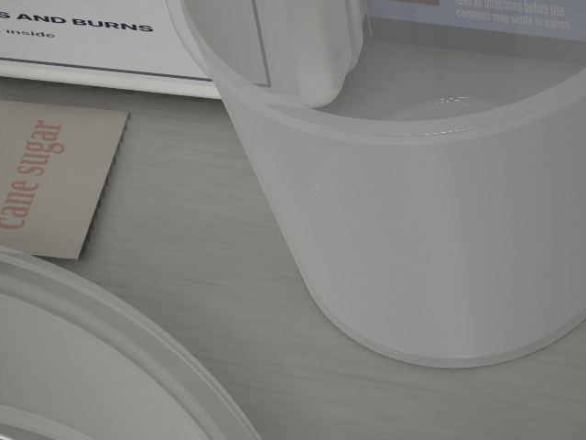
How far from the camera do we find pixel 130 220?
0.466 meters

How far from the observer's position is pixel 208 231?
45.9cm

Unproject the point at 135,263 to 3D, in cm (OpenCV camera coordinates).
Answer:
(-4.3, 1.2, 45.7)

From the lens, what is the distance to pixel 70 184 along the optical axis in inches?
18.56

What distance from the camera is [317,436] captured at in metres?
0.417

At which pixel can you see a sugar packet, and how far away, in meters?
(9, 201), 0.470 meters

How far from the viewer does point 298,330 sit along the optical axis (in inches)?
17.16

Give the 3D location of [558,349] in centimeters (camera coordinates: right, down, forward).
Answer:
(6.6, 3.2, 42.1)

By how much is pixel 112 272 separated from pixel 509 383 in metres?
0.113

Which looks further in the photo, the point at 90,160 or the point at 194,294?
the point at 90,160

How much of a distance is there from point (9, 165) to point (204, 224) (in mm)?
61

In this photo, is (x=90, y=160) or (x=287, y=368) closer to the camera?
(x=287, y=368)

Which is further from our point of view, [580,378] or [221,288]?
[221,288]

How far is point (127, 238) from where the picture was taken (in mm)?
462

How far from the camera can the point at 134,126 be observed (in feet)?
1.595

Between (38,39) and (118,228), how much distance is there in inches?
2.37

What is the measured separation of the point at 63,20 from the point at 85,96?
32 mm

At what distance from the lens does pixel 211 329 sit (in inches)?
17.33
